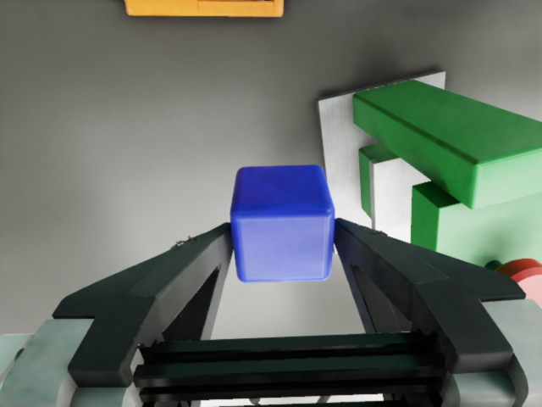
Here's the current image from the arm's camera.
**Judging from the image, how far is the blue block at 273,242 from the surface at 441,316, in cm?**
Just about 7.4 centimetres.

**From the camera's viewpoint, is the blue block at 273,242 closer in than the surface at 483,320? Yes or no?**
No.

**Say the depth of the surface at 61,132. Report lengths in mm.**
290 millimetres.

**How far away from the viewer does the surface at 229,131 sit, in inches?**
It's roughly 12.4 inches from the lens.

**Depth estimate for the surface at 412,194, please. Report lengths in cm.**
22.3 centimetres, roughly.

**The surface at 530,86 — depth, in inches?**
Its depth is about 13.8 inches.

